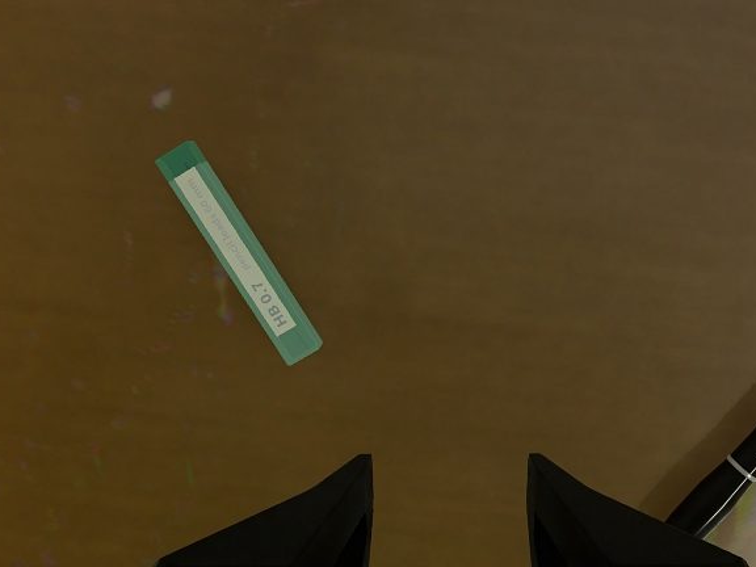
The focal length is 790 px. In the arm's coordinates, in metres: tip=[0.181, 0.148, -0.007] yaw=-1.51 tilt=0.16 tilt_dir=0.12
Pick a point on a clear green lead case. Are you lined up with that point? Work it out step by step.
Clear green lead case: pixel (280, 316)
Where the gripper would land: (451, 401)
Offset right in the picture: about -0.046 m
Offset up in the picture: about 0.027 m
Picture right, in the arm's axes = (cos(yaw), sin(yaw)) = (cos(-1.51), sin(-1.51)) = (0.061, -0.998)
Picture up, in the arm's axes = (-sin(yaw), cos(yaw)) = (0.998, 0.061)
Move = offset right * picture right + offset up * picture up = -0.046 * (0.061, -0.998) + 0.027 * (0.998, 0.061) = (0.024, 0.048) m
Target = tip + move = (0.181, 0.148) + (0.024, 0.048) = (0.205, 0.196) m
Distance to move = sqrt(0.024^2 + 0.048^2) = 0.054 m
Lined up (within 0.02 m)? 0.054 >= 0.02, so no
